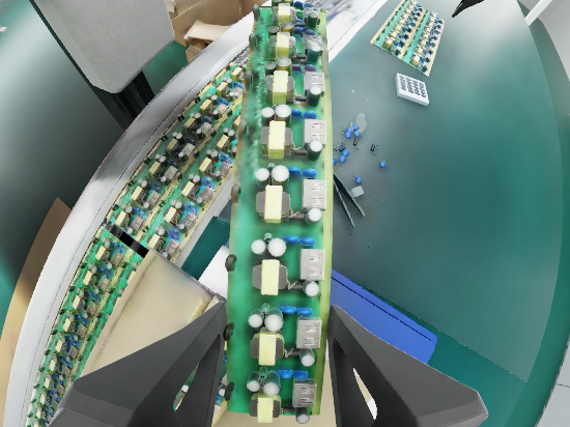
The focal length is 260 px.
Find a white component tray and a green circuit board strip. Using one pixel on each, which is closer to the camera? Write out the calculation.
White component tray: pixel (412, 91), depth ≈ 27.4 cm
Green circuit board strip: pixel (298, 148), depth ≈ 11.6 cm
Depths: 11.6 < 27.4
Answer: green circuit board strip
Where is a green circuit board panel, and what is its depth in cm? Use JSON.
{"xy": [425, 33], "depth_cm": 30.1}
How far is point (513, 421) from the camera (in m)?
0.843
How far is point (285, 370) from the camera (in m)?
0.110
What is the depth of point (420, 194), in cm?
25.6
